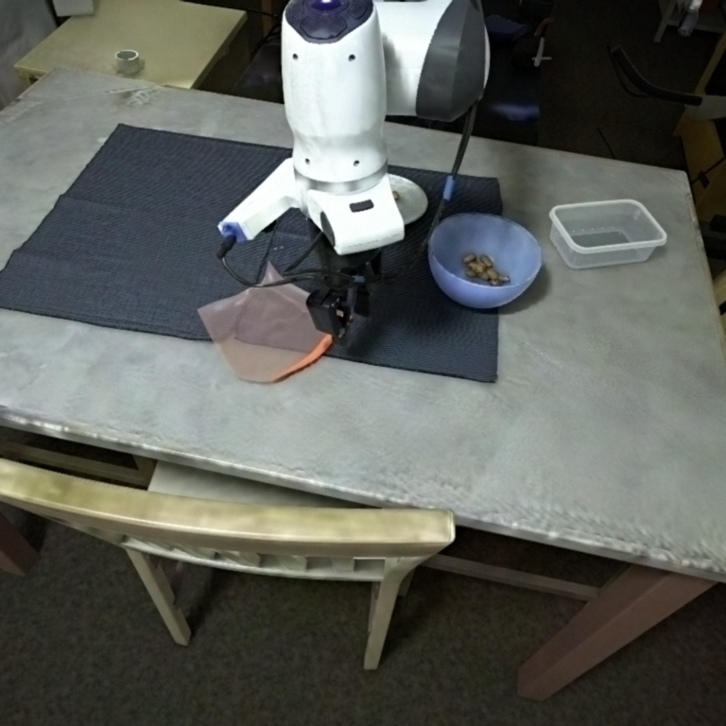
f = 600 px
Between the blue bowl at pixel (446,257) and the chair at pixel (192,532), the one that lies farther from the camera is the blue bowl.
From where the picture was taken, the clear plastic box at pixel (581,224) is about 36.9 inches away.
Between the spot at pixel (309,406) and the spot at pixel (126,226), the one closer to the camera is the spot at pixel (309,406).
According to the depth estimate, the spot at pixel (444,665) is 48.6 inches from the camera.
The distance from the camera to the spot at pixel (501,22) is 56.7 inches.
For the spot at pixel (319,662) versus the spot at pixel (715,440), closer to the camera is the spot at pixel (715,440).
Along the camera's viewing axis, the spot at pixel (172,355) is 29.1 inches out.
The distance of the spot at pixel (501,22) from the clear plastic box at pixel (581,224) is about 30.7 inches.
